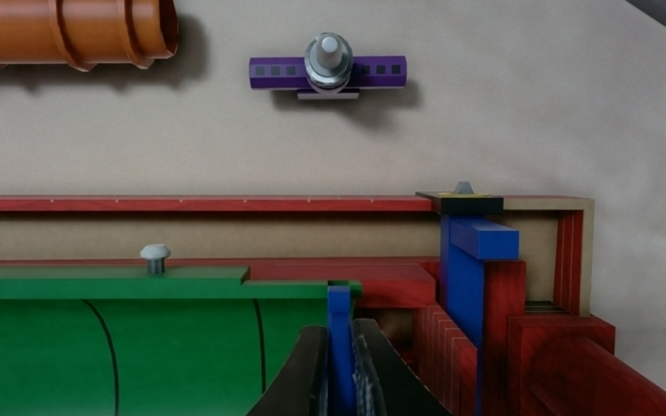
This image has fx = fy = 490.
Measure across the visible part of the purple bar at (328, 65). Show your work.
Actual span ≈ 7.2 cm
Edges: (249, 65), (406, 65)
Span in pixels = 406 - 249 = 157 px
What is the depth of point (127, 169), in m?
0.25
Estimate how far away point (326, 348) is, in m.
0.11
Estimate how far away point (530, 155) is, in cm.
25.6
